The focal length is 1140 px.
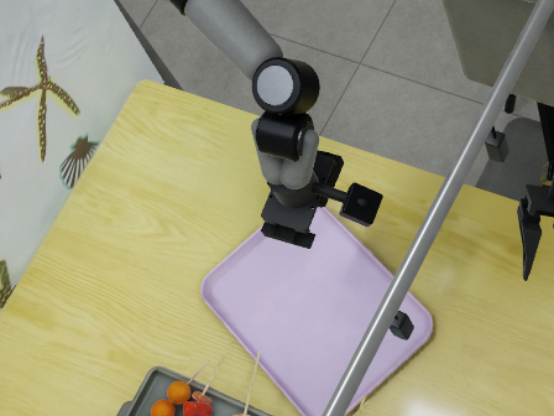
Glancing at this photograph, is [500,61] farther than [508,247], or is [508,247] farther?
[508,247]

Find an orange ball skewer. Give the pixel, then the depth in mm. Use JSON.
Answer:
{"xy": [177, 389], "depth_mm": 1541}

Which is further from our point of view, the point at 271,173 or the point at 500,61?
the point at 500,61

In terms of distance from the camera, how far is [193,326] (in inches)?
66.14

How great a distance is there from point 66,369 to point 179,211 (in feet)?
0.963

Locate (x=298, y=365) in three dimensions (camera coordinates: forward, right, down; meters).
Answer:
(1.597, 0.030, 0.222)

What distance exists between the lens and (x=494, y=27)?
55.35 inches

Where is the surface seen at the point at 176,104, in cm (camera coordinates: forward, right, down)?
(186.3, -16.2, -16.7)

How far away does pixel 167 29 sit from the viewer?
290.9cm

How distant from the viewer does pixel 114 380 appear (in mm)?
1681

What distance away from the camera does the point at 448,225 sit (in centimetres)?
162.5

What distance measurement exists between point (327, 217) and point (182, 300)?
0.249 meters

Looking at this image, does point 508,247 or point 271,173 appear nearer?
point 271,173

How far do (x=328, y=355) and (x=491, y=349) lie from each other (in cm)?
22.9

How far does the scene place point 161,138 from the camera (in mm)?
1844

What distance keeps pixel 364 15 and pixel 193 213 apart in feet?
3.740

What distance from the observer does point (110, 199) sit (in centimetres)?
182.1

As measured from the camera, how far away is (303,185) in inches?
53.93
